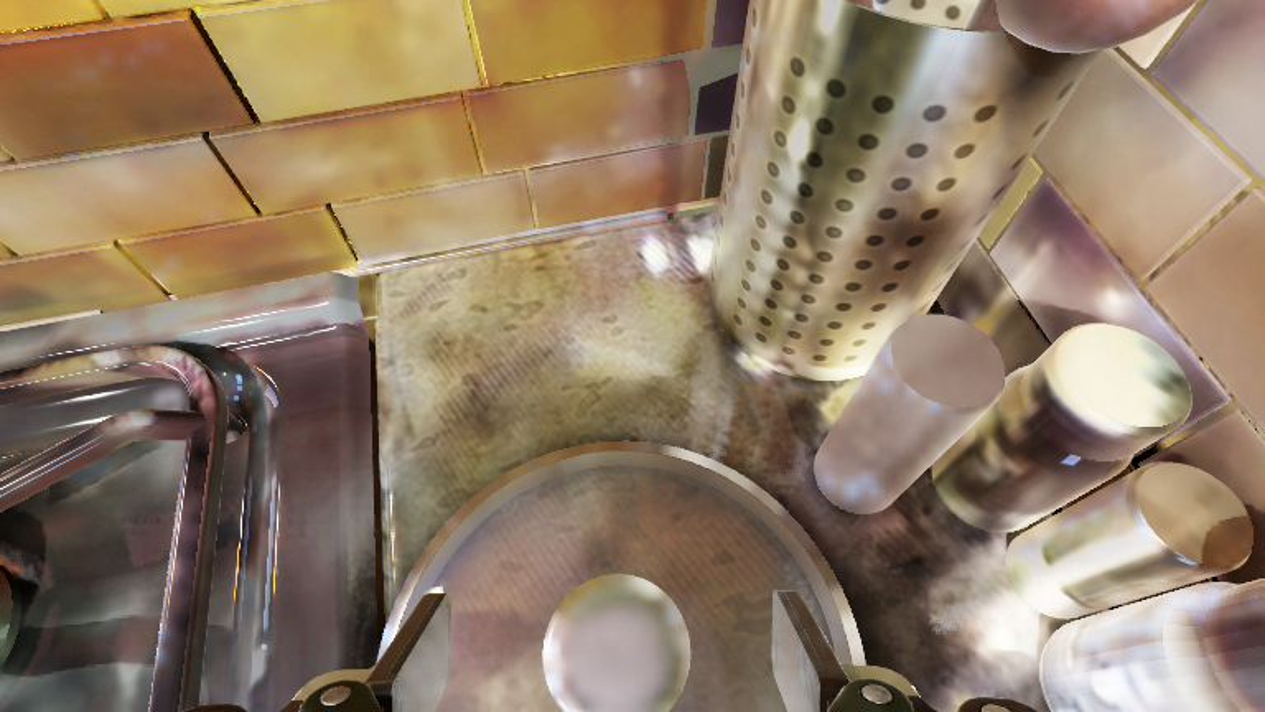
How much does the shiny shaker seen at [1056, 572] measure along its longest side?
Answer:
8.4 cm
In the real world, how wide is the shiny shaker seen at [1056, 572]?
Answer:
3.9 cm
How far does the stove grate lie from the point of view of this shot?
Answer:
27.5 cm
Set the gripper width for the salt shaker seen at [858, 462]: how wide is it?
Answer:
3.8 cm
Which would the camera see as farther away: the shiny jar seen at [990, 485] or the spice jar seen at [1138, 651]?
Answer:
the shiny jar
